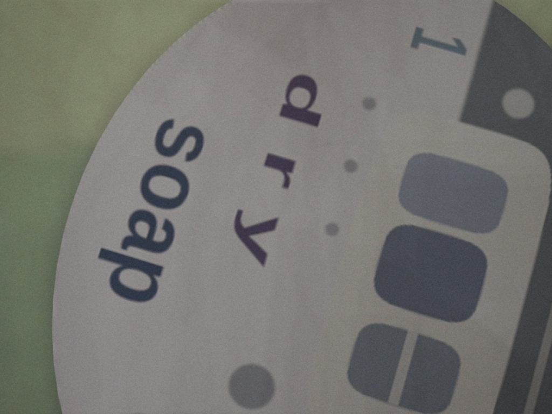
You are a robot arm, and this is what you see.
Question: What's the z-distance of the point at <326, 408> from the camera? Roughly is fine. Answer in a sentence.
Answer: I'd estimate 4cm.

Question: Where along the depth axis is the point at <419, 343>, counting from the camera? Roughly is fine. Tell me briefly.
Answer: Roughly 4cm.

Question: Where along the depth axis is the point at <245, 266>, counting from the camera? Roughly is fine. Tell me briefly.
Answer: Estimated at 4cm.

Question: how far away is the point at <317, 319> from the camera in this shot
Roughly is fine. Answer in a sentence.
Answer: Its depth is about 4cm.

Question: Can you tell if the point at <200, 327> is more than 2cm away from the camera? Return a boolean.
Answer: true

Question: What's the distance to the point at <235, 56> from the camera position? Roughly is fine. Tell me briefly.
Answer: About 4cm from the camera.

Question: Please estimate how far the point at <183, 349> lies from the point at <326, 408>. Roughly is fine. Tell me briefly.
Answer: Around 1cm, point to point.

